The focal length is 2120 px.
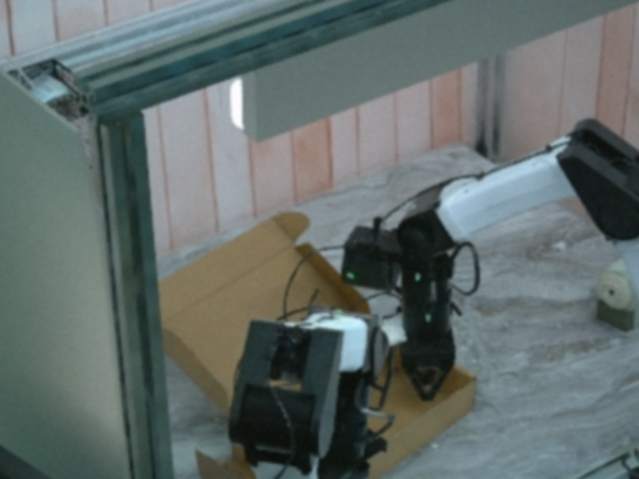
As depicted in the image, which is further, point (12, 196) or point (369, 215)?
point (369, 215)

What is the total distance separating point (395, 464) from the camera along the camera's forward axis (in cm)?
258.3

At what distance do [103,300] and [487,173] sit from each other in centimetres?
100.5

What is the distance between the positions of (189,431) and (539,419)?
0.438 meters

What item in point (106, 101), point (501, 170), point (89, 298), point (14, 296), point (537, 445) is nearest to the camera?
point (106, 101)

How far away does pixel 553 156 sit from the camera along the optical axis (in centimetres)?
239.3

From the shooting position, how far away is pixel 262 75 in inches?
59.72

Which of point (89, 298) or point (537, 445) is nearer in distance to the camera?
point (89, 298)

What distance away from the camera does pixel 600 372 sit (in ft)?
8.985

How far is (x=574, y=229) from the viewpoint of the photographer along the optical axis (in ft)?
9.909

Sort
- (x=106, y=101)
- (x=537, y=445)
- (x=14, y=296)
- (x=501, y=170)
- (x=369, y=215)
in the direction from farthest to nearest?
(x=369, y=215) > (x=537, y=445) > (x=501, y=170) > (x=14, y=296) > (x=106, y=101)

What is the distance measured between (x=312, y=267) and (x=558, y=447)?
40.5cm

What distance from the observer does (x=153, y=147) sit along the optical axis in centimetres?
289.8

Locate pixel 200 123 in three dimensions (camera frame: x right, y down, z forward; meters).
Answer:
(-0.165, -0.160, 2.930)

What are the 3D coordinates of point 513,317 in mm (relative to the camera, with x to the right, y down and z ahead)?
(260, 104, 2842)

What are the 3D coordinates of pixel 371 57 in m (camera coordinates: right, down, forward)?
(0.038, -0.135, 1.574)

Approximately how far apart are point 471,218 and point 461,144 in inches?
30.12

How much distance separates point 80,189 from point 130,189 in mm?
35

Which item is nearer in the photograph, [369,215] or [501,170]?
[501,170]

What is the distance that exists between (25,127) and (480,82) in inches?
69.00

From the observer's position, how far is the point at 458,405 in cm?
264.0

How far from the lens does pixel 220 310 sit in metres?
2.680

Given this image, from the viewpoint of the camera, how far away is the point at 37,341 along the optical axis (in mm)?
1654
